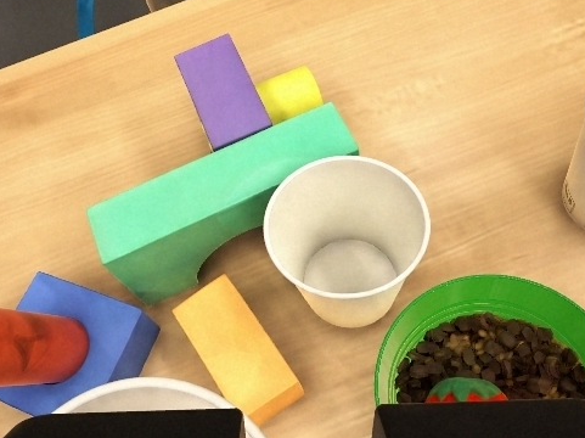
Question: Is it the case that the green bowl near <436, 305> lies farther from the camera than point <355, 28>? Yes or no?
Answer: no

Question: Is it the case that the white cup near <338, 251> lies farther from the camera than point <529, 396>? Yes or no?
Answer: yes

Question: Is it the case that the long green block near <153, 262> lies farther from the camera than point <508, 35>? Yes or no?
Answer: no

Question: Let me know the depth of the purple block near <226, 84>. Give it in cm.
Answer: 37.2

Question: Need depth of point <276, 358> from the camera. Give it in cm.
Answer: 33.6

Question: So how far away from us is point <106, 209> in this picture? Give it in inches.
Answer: 13.6

